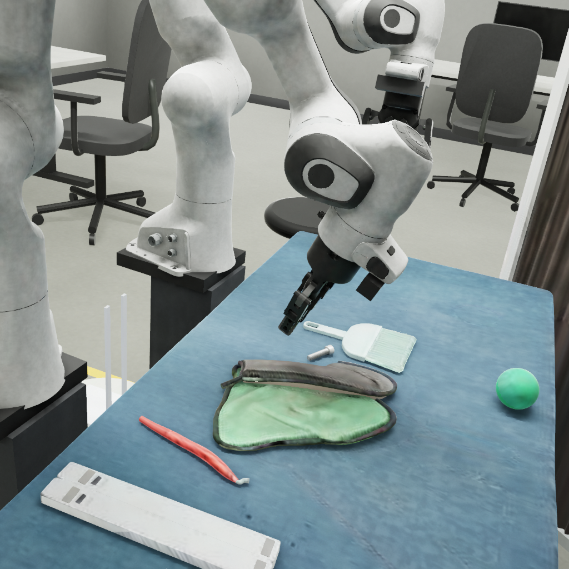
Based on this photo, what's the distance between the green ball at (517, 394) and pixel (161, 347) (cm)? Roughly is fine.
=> 72
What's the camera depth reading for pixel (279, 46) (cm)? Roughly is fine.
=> 80
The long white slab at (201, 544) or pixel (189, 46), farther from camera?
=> pixel (189, 46)
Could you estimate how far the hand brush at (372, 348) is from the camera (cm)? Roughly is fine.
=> 108
